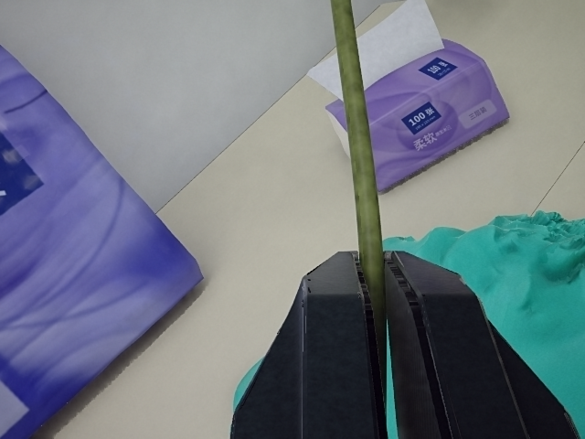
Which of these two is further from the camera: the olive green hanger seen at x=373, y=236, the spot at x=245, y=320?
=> The spot at x=245, y=320.
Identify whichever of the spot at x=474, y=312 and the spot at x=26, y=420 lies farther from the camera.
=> The spot at x=26, y=420.
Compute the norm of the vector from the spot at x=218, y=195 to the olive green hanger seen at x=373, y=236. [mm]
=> 542 mm.
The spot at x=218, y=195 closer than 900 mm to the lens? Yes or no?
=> Yes.
